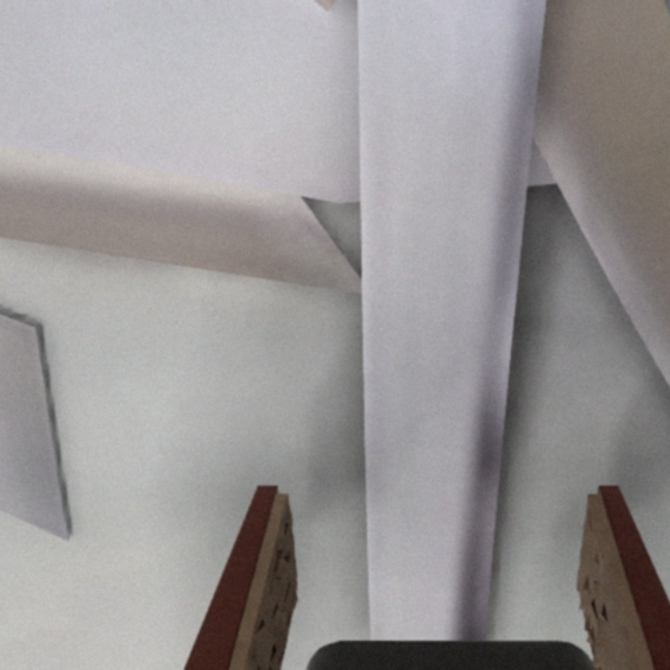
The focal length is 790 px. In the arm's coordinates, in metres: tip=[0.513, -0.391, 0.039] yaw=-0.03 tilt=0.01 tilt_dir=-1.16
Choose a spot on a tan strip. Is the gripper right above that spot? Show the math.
Tan strip: pixel (633, 90)
Going straight down, the gripper lands at: (437, 506)
Offset right in the image ≈ 0.029 m
Offset up in the image ≈ 0.078 m
Image right, in the arm's axes = (cos(yaw), sin(yaw)) = (cos(-0.03), sin(-0.03)) = (1.000, -0.030)
Image up, in the arm's axes = (-sin(yaw), cos(yaw)) = (0.030, 1.000)
Move = offset right × image right + offset up × image up = 0.029 × (1.000, -0.030) + 0.078 × (0.030, 1.000) = (0.031, 0.077) m
New position = tip + move = (0.513, -0.391) + (0.031, 0.077) = (0.544, -0.314) m
Distance to move = √(0.031² + 0.077²) = 0.083 m
Lined up (within 0.02 m)? 0.083 ≥ 0.02, so no
